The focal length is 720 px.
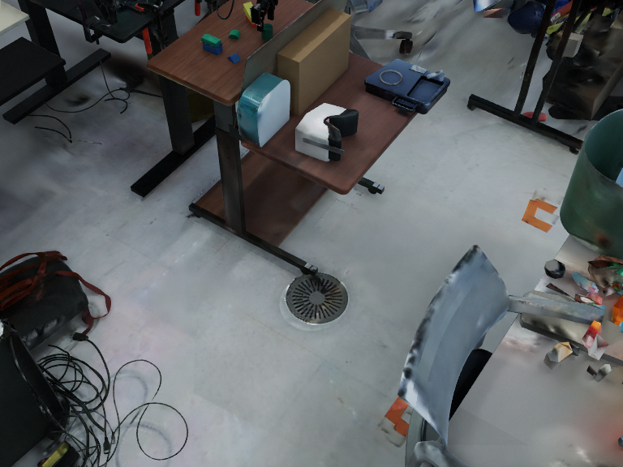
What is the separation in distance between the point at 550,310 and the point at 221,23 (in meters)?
1.434

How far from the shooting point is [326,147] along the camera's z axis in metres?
2.178

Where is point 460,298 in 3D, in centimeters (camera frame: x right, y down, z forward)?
(35.9, 15.7, 173.5)

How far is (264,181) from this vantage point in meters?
2.951

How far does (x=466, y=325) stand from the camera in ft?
5.697

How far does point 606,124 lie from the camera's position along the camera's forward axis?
2.040m

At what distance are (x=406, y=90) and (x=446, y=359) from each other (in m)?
1.063

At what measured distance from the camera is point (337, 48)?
94.31 inches

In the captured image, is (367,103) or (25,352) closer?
(25,352)

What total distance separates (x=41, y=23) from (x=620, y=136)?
237.4 centimetres

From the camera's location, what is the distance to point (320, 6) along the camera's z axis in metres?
2.318

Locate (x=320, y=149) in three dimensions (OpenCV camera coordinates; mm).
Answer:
(26, -257, 2206)

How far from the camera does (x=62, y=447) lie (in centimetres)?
219.9

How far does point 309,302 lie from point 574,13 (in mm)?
1493

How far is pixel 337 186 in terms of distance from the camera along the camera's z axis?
7.121ft

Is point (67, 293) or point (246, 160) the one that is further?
point (246, 160)
